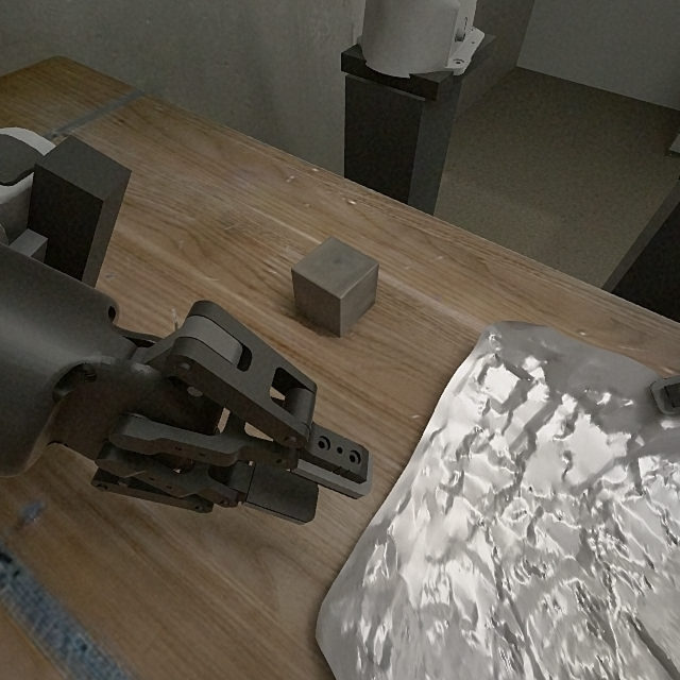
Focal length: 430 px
Question: Estimate the camera's range to the grey block @ (x=329, y=299). (in metres)
Answer: 0.350 meters.

Question: What distance is the point at (x=634, y=633) from the camera at in metres?
Answer: 0.247 meters.

Question: Which is further off, the point at (x=600, y=313) or the point at (x=17, y=346)?
Answer: Probably the point at (x=600, y=313).

Question: depth from camera for the point at (x=351, y=415)
(in metres)
Answer: Somewhere near 0.339 meters.

Question: Find the distance between the point at (x=580, y=398) and the camera. (in metres)
Answer: The camera is 0.310 meters from the point at (x=580, y=398).

